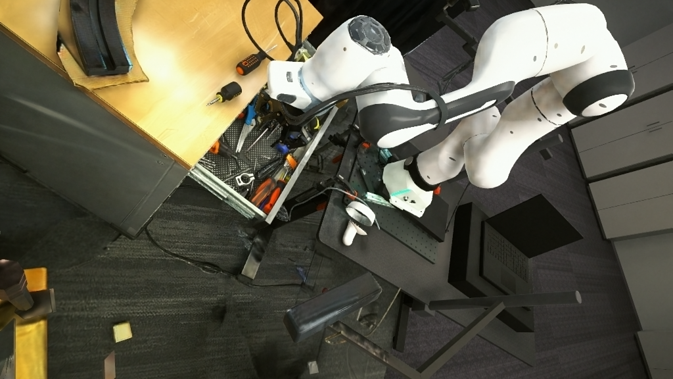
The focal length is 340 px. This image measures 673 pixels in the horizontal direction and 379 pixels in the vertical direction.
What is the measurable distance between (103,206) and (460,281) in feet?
4.055

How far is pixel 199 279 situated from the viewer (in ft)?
4.782

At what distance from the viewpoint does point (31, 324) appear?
1.924 ft

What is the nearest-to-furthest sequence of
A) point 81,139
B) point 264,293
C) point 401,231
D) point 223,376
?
point 81,139 < point 401,231 < point 223,376 < point 264,293

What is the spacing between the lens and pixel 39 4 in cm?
60.4

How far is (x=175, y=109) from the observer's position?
699 millimetres

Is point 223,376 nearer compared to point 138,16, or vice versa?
point 138,16

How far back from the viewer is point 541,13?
0.533 m

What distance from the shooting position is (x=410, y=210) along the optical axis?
1.176 meters

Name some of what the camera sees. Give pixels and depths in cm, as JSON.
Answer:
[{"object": "black curved track", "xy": [92, 49], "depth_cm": 56.2}, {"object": "hand controller", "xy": [363, 221], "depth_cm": 107.7}, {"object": "open drawer", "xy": [265, 219], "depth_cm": 82.5}, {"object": "blue scissors", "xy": [244, 131], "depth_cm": 91.5}, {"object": "laptop", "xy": [505, 240], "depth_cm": 144.5}, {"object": "black screwdriver", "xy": [247, 66], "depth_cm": 81.1}]

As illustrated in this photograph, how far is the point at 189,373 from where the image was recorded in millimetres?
1330

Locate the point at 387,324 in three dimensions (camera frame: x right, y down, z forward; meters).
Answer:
(0.305, 0.808, 2.026)

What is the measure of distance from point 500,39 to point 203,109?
59.0 cm

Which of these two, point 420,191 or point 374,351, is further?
point 420,191

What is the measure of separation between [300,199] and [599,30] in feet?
2.999

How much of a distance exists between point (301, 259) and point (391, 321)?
0.715 metres

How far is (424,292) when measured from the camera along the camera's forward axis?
1177mm

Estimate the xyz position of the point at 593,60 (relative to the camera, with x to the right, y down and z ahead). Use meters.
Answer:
(0.446, -0.223, 0.586)
